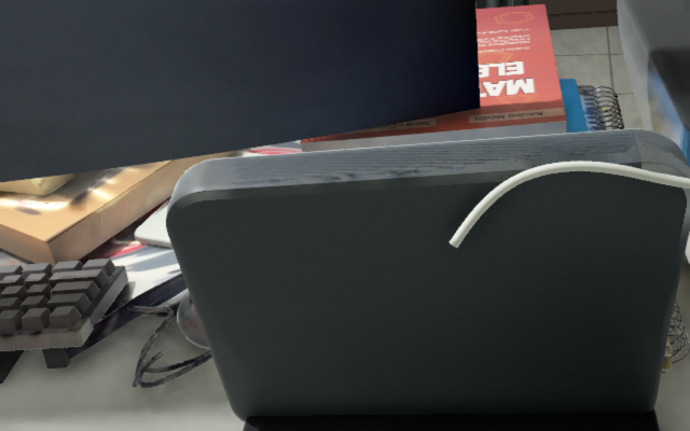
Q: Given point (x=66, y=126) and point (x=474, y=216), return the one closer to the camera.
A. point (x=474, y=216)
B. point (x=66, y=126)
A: A
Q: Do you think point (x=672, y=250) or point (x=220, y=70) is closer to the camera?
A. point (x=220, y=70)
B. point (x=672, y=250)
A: B
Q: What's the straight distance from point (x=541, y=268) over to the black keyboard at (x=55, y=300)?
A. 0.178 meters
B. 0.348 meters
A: B
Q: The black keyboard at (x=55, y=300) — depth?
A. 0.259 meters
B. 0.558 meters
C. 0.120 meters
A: B
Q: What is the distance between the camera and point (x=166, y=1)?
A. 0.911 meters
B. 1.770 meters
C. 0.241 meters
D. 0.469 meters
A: D
